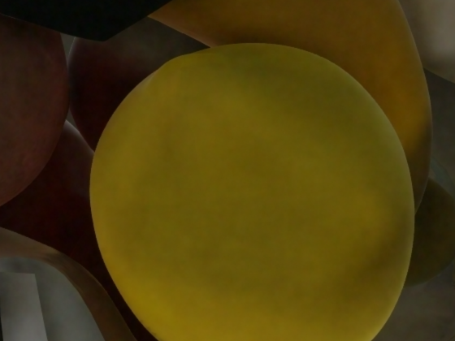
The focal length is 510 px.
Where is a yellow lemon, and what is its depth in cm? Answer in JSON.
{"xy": [265, 148], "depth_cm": 7.6}
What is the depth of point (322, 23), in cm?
10.5
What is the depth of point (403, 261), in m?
0.09
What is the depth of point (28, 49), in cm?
9.7
